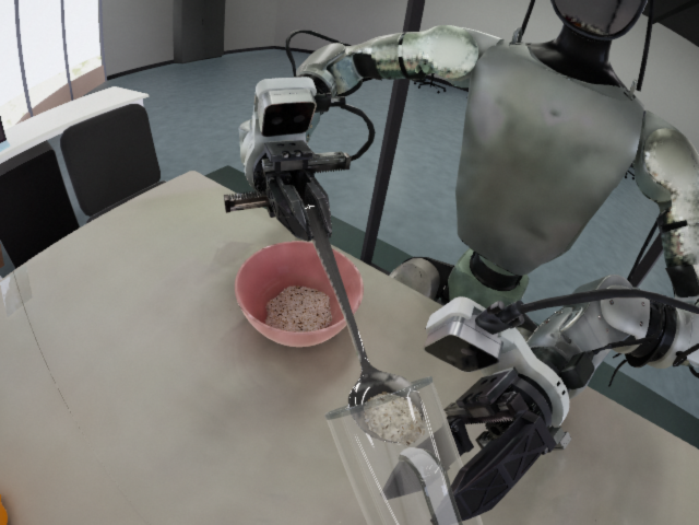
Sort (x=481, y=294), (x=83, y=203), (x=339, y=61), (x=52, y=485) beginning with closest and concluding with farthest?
1. (x=52, y=485)
2. (x=339, y=61)
3. (x=481, y=294)
4. (x=83, y=203)

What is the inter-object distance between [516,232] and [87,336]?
1.801 feet

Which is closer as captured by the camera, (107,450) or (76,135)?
(107,450)

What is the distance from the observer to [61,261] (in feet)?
1.236

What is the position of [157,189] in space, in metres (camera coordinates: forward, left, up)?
(0.544, 0.360, 0.136)

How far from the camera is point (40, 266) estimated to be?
1.186ft

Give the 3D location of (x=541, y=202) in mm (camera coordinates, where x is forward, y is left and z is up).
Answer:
(337, -221, 69)

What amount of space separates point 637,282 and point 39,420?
134.6 centimetres

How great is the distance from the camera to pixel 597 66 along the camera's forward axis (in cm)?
24.0

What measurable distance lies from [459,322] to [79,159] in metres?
1.382

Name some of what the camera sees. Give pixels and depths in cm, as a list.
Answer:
- pink bowl (291, 267): 39.8 cm
- silver spoon (377, 381): 19.4 cm

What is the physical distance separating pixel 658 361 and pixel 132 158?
1586 mm

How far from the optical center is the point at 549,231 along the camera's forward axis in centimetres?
35.6

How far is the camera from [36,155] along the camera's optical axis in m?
1.063

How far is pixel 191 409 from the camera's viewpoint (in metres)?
0.272

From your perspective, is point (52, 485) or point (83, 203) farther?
point (83, 203)

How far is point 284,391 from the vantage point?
30.5 centimetres

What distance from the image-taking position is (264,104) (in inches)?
8.78
